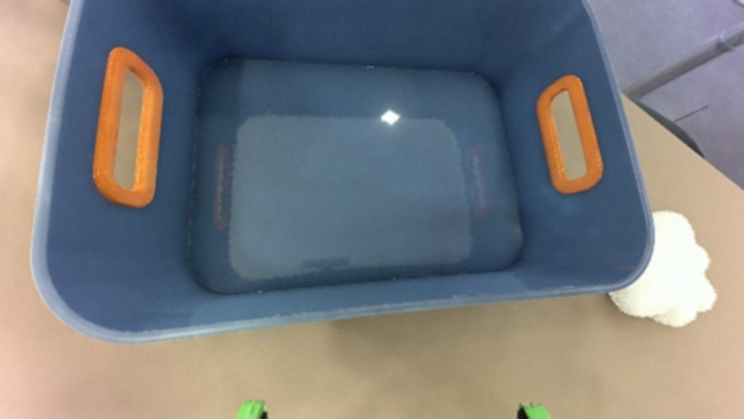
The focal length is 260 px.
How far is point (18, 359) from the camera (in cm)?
16.0
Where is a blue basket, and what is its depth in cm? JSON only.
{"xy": [402, 143], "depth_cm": 21.8}
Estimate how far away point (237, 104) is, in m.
0.20
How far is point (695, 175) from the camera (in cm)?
28.4
